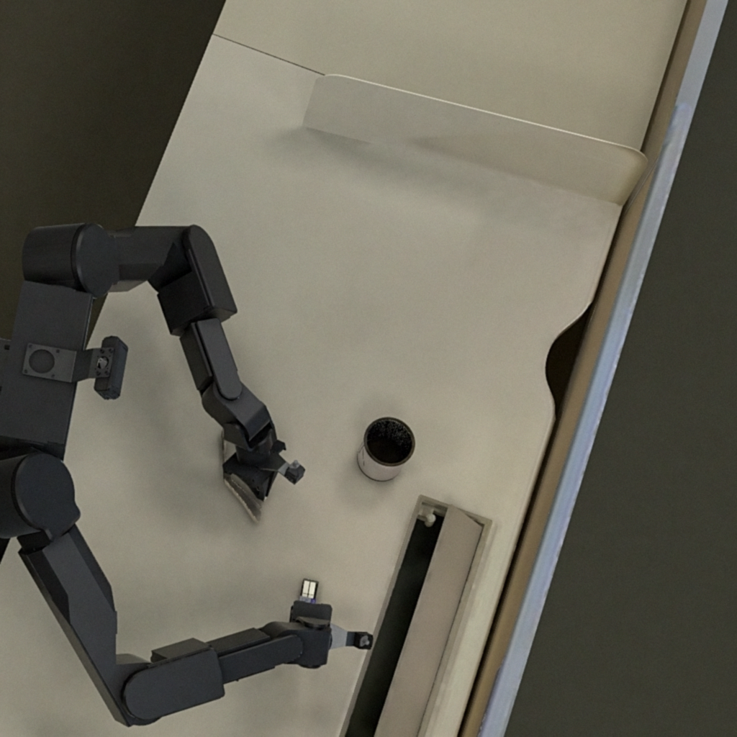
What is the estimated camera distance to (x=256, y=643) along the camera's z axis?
4.12 metres

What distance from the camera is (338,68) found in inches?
190.24

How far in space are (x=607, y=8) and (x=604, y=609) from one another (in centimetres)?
124.2

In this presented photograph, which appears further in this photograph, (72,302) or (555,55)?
(555,55)

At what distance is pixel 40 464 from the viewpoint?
3.92 m

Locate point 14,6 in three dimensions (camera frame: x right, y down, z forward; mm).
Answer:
(-770, -789, 5615)

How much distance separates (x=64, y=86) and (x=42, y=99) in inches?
2.24

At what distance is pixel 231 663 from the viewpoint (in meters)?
4.09

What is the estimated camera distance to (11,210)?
5.44m

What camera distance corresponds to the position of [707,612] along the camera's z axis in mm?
5358

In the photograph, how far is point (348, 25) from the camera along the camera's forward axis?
191.72 inches

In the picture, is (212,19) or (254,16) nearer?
(254,16)

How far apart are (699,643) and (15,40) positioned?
6.389 feet

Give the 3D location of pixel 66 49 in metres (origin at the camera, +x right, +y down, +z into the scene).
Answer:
(-0.655, -0.693, 5.597)

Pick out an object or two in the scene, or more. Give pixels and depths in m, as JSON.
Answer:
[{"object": "silver stapler", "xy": [254, 511], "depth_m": 4.467}, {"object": "cable tray", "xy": [429, 638], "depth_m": 4.424}, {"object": "cup", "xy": [387, 450], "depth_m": 4.565}]

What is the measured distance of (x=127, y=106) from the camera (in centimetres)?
557.0

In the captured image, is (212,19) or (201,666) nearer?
(201,666)

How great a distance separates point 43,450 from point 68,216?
5.108 feet
